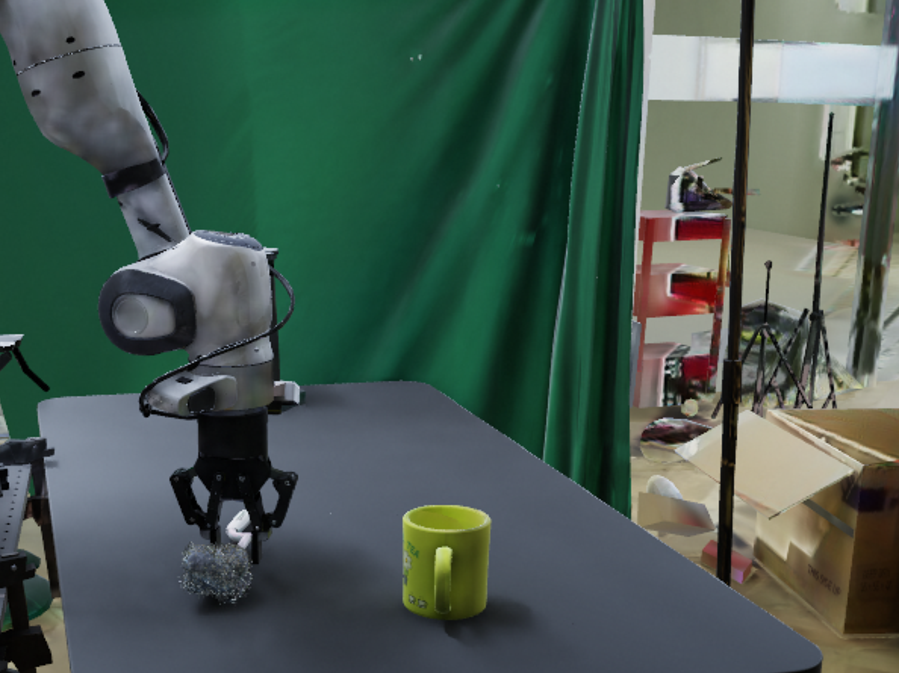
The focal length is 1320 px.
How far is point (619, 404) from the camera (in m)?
2.207
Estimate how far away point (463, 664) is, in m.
1.210
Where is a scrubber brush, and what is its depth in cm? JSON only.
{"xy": [200, 566], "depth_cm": 131.7}
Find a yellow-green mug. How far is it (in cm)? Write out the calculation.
Position in the image: (442, 536)
Edge pixels: (404, 562), (488, 562)
Size in pixels = 488 - 404 = 84 px
Physical size: about 8.4 cm
Depth = focal length * physical size / size in pixels = 1320 * 8.4 / 84 = 132.0 cm
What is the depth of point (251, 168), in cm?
235.7
